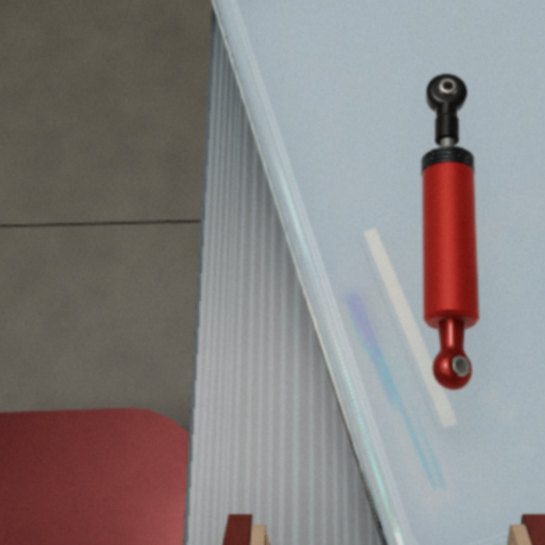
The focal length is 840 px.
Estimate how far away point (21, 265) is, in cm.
106.3
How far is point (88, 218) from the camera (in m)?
1.083
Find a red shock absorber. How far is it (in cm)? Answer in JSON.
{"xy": [459, 264], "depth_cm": 16.8}
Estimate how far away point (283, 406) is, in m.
0.216
